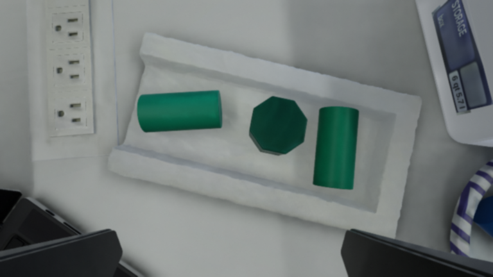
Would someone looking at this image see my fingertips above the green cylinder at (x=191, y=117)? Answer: No
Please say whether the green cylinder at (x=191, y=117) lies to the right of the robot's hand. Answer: No
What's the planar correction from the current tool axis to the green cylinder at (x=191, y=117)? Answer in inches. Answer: 1.4 to the left, 0.6 down
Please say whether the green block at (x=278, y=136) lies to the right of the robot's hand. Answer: Yes
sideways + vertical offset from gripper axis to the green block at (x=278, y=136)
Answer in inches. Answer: 1.1 to the right, 0.8 down
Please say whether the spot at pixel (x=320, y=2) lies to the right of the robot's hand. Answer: Yes
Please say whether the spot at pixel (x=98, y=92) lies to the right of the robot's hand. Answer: No
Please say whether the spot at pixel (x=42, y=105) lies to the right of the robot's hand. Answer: No
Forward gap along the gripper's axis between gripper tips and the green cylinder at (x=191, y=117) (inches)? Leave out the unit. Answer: 4.7
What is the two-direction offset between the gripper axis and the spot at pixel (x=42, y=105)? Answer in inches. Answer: 6.8 to the left, 1.0 down
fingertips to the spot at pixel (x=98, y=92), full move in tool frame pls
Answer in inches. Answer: 4.9 to the left, 0.6 down, 6.6 forward
